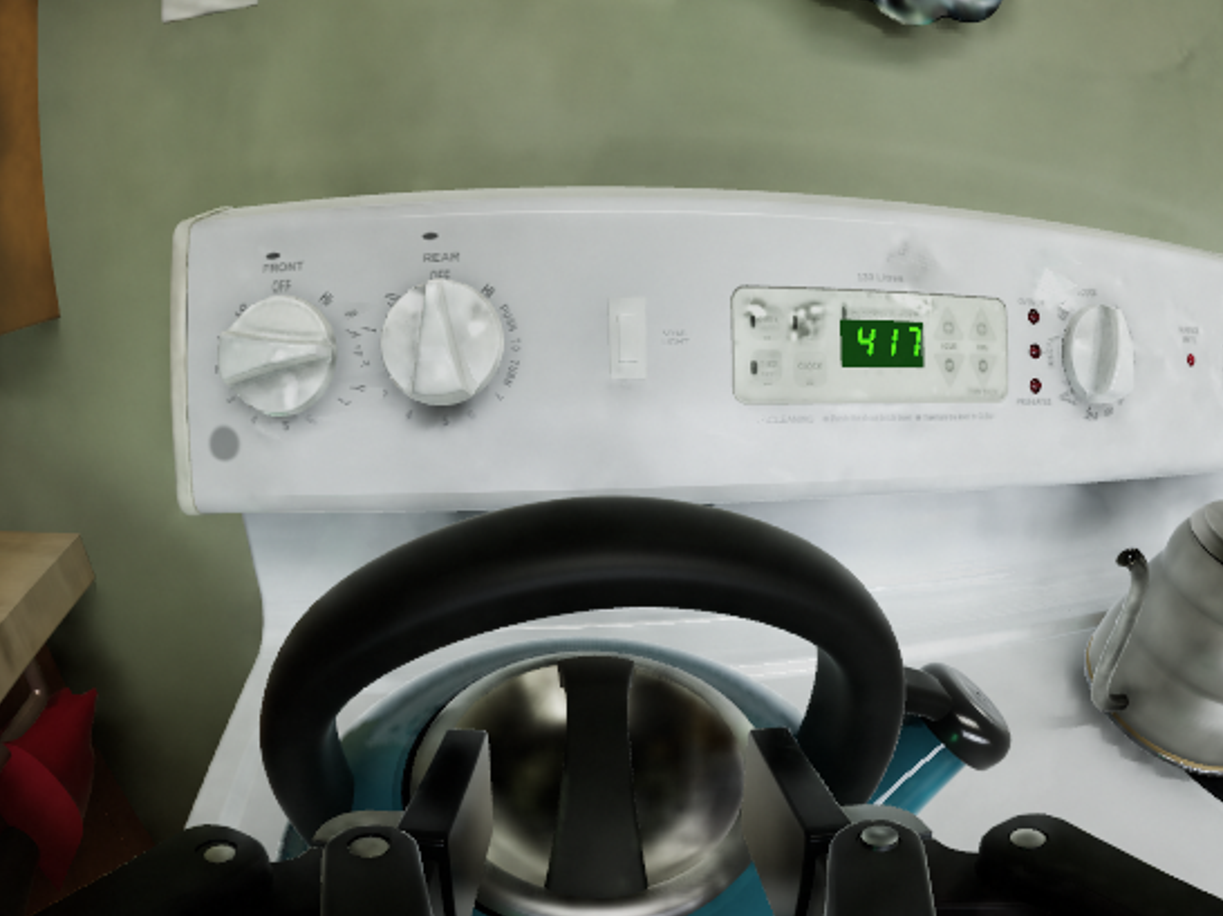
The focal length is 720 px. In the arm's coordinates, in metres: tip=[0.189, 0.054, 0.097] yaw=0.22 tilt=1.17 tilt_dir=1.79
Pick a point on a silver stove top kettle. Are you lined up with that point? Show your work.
Silver stove top kettle: pixel (1195, 688)
Where the gripper would land if lowered straight down: (612, 879)
Offset right in the picture ≈ 0.292 m
Offset up in the picture ≈ 0.097 m
Picture right, in the arm's axes = (cos(yaw), sin(yaw)) = (cos(0.22), sin(0.22)) = (0.976, 0.218)
Picture up, in the arm's axes = (-sin(yaw), cos(yaw)) = (-0.218, 0.976)
Move = offset right × picture right + offset up × picture up = 0.292 × (0.976, 0.218) + 0.097 × (-0.218, 0.976) = (0.264, 0.158) m
Target = tip + move = (0.189, 0.054) + (0.264, 0.158) = (0.453, 0.212) m
Distance to move = √(0.264² + 0.158²) = 0.308 m
Lined up (within 0.02 m)? 0.308 ≥ 0.02, so no
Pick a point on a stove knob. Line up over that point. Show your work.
Stove knob: pixel (419, 346)
Where the gripper would land if lowered straight down: (612, 879)
Offset right in the picture ≈ -0.073 m
Offset up in the picture ≈ 0.178 m
Picture right, in the arm's axes = (cos(yaw), sin(yaw)) = (cos(0.22), sin(0.22)) = (0.976, 0.218)
Picture up, in the arm's axes = (-sin(yaw), cos(yaw)) = (-0.218, 0.976)
Move = offset right × picture right + offset up × picture up = -0.073 × (0.976, 0.218) + 0.178 × (-0.218, 0.976) = (-0.110, 0.158) m
Target = tip + move = (0.189, 0.054) + (-0.110, 0.158) = (0.079, 0.212) m
Distance to move = √((-0.110)² + 0.158²) = 0.193 m
Lined up already (within 0.02 m)? 0.193 ≥ 0.02, so no
